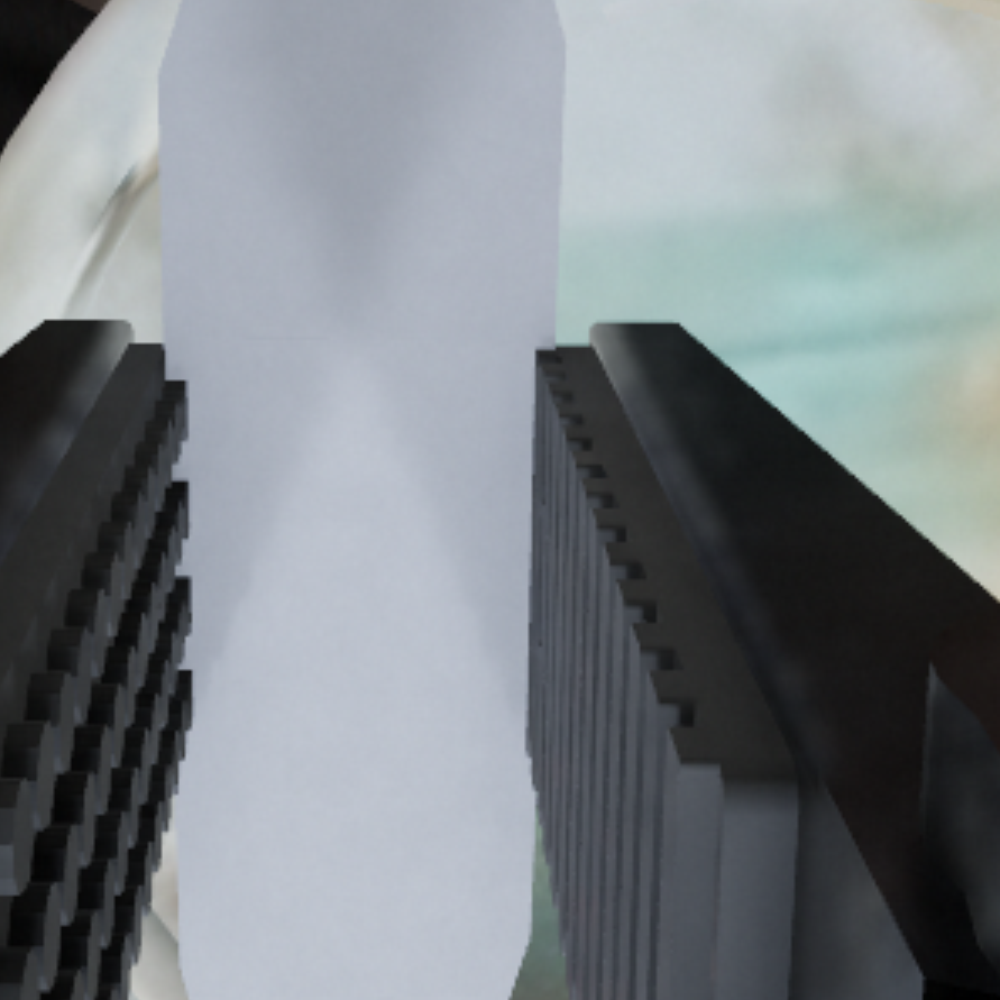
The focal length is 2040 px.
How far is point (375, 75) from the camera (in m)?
0.100
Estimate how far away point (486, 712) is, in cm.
10.7
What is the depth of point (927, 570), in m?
0.065
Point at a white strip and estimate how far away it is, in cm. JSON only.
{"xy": [409, 153], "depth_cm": 10.1}
